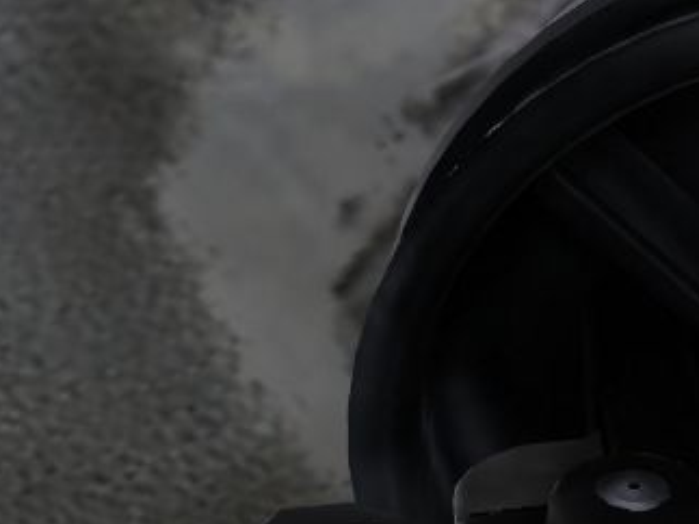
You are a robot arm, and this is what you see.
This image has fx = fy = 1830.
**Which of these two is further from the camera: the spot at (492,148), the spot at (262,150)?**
spot at (262,150)

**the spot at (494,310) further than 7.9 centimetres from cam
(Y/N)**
Y.

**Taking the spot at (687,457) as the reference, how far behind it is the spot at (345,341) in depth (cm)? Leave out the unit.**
11.3

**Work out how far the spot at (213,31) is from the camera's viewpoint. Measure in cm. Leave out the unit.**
22.6

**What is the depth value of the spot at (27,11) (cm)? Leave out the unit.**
22.5

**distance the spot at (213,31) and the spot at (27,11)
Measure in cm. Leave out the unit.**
2.2

